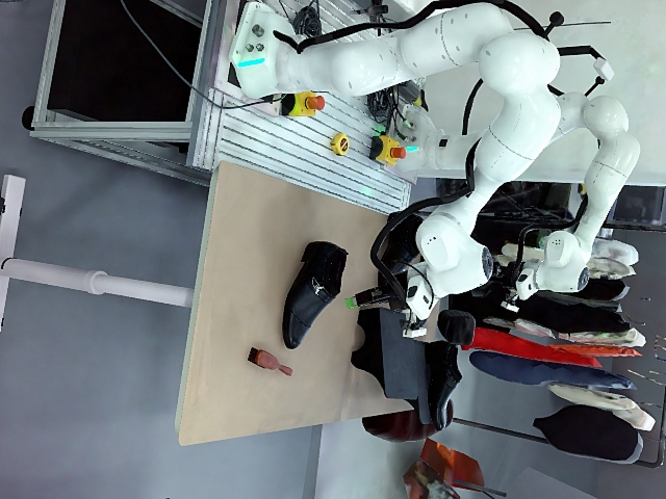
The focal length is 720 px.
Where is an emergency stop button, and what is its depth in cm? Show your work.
Location: (388, 150)
Endpoints: (371, 141), (396, 159)
Size in the image = √((396 − 371)² + (159 − 141)²) = 31 px
Actual size ≈ 9.9 cm
Depth = focal length × actual size ÷ size in the image = 720 × 9.9 ÷ 31 = 229.9 cm
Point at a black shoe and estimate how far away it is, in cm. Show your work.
Location: (310, 295)
Endpoints: (292, 349), (333, 243)
Size in the image = √((333 − 292)² + (349 − 243)²) = 114 px
Actual size ≈ 27.4 cm
Depth = focal length × actual size ÷ size in the image = 720 × 27.4 ÷ 114 = 173.1 cm
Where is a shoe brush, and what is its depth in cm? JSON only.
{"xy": [269, 362], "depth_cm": 165.1}
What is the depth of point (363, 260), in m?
2.033
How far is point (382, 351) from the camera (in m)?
1.976
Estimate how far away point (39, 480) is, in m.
2.240
